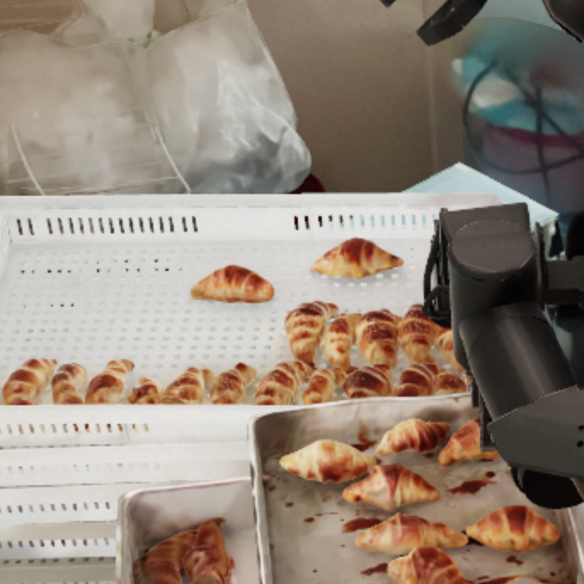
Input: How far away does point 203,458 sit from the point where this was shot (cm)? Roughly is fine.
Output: 223 centimeters.
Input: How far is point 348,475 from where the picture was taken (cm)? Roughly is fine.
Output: 207 centimeters from the camera.
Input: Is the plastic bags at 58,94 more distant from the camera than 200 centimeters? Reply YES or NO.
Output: YES.
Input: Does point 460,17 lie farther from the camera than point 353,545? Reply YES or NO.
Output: YES.
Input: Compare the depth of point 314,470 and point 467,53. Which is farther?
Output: Point 467,53 is farther.
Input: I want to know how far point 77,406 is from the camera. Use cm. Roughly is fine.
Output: Depth: 221 centimeters.
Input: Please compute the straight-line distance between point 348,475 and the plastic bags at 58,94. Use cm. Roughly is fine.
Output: Looks like 154 centimeters.
